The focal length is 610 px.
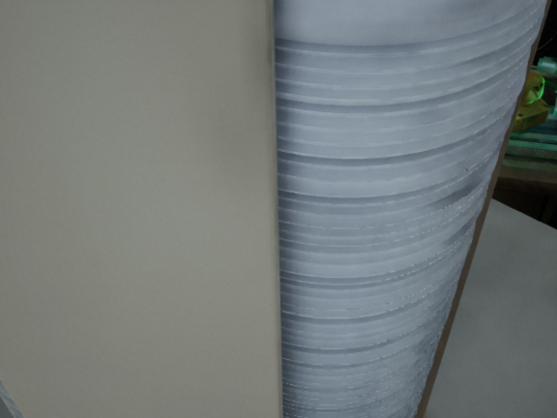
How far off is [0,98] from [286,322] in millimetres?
95

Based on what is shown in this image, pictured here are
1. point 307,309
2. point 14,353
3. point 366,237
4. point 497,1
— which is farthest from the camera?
point 14,353

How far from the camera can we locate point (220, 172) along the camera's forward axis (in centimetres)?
12.9

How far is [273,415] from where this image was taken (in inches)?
7.83

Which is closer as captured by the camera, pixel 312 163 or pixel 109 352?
pixel 312 163

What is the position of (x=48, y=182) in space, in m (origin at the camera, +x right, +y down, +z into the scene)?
(-0.051, -0.006, 0.138)

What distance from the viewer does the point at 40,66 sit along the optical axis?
11.7 centimetres

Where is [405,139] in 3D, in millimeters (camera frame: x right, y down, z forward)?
(26, -14, 125)

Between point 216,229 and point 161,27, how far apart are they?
5.0cm

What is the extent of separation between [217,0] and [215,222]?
2.09 inches

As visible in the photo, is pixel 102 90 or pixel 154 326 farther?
pixel 154 326

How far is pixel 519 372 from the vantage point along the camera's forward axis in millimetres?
513

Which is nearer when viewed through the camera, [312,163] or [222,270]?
[312,163]

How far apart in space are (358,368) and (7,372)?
11.4 centimetres

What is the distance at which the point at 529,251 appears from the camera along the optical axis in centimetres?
61.4

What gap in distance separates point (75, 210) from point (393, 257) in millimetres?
78

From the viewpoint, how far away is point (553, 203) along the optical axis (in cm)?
99.6

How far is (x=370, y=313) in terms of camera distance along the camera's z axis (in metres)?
0.168

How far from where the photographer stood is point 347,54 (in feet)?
0.363

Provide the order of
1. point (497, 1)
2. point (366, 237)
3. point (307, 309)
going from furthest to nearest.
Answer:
point (307, 309), point (366, 237), point (497, 1)

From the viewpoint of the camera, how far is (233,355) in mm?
177

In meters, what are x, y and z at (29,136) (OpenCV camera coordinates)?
(-0.052, -0.015, 0.130)

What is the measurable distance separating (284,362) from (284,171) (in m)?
0.080
